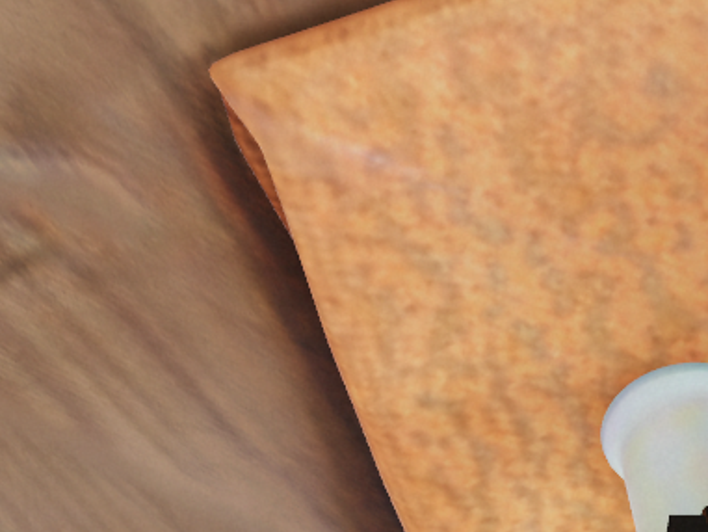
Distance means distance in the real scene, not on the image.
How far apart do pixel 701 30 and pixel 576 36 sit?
18 mm

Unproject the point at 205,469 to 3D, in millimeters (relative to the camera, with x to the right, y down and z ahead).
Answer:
(-28, 39, 227)

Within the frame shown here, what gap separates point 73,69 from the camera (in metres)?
0.181

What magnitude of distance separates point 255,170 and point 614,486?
0.089 m

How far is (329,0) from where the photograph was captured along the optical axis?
17.4 centimetres

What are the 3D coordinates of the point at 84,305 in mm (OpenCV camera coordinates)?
(-47, 7, 206)

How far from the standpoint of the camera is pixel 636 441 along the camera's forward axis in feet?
0.646

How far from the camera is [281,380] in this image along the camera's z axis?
214 millimetres

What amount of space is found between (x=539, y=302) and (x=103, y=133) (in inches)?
2.98

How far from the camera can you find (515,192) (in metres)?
0.183

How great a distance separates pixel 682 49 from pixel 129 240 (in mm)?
94

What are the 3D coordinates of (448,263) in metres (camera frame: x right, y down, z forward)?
(0.015, 0.000, 0.190)

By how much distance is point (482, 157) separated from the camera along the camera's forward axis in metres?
0.179

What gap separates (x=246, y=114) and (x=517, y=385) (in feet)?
0.222

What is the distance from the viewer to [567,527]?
0.728 feet

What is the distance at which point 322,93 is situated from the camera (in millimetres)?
175

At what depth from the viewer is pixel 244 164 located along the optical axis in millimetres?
190
